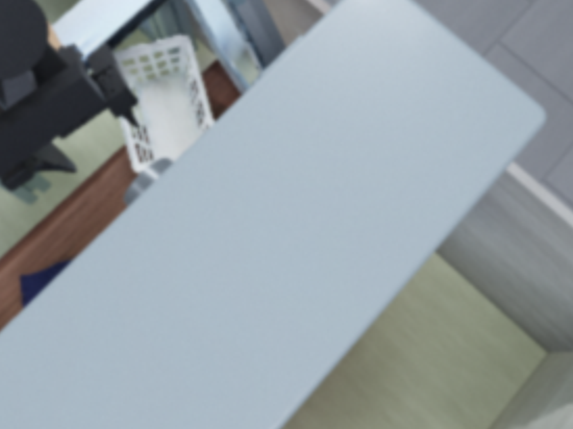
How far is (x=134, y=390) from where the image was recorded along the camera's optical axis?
0.424 meters

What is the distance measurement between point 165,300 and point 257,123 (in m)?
0.111

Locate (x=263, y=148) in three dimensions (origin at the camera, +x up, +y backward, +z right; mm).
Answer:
(38, -448, -13)

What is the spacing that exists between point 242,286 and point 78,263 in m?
0.090

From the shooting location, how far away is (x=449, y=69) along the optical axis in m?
0.456

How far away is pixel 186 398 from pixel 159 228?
0.091 metres

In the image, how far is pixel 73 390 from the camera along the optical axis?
425 millimetres

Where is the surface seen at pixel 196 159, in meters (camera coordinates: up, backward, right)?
(0.032, -0.447, -0.051)

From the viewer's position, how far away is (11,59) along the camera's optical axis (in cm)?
48.6

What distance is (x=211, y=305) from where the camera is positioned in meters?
0.432

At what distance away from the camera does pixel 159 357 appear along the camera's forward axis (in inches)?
16.82

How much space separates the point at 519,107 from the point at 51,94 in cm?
29.5

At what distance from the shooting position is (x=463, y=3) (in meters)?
1.907

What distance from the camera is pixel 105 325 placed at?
1.413 ft
